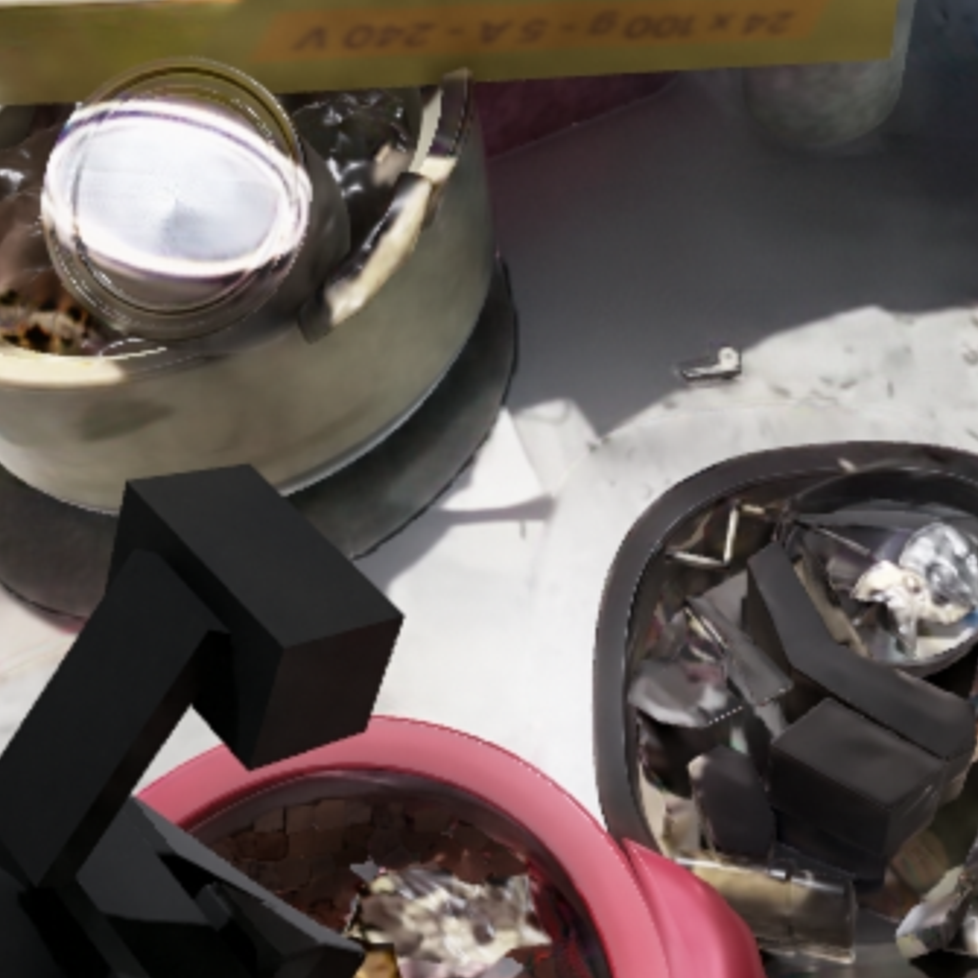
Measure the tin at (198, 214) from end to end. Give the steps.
Actual span ≈ 9.2 cm
Edges: (67, 124), (314, 294)
Span in the image = √((314 - 67)² + (294 - 124)²) = 300 px
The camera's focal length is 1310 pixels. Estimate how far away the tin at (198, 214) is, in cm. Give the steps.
Distance = focal length × actual span / span in the image = 1310 × 9.2 / 300 = 40.2 cm
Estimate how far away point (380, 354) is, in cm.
46.8
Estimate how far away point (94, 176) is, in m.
0.412
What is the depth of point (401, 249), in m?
0.440
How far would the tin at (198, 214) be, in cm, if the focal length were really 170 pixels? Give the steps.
Distance = focal length × actual span / span in the image = 170 × 9.2 / 300 = 5.2 cm
